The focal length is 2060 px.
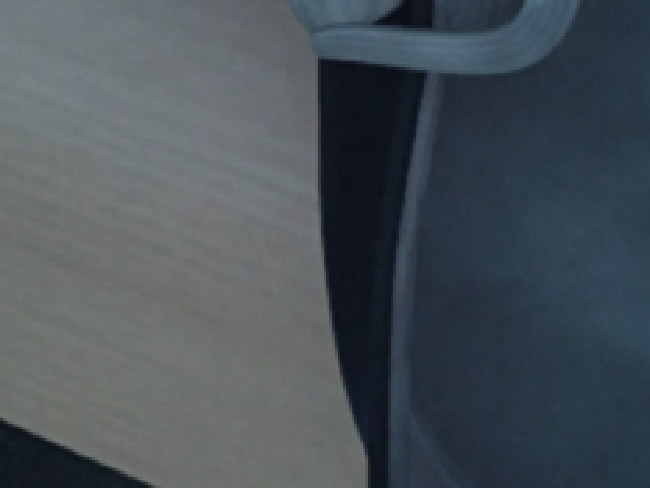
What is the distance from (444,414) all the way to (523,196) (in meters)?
0.027

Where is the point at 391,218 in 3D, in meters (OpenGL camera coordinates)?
(0.006, 0.002, -0.189)

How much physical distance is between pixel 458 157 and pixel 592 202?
15 millimetres

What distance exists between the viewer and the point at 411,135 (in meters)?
0.188

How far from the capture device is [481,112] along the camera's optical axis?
217mm

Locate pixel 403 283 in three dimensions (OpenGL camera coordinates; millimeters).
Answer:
(7, -4, -189)

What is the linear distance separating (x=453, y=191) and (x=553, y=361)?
0.070 feet

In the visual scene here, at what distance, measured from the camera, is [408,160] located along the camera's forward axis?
189 mm

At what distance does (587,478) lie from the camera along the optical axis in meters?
0.228

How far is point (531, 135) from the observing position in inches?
8.51

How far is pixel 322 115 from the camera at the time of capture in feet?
0.716

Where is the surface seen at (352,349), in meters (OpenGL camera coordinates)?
(0.003, -0.011, -0.207)

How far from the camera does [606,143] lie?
21.4 cm

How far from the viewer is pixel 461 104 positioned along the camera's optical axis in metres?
0.218

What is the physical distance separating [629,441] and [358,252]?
0.139 feet

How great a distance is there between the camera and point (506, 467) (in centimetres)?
23.0

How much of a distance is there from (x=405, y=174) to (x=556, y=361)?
43mm
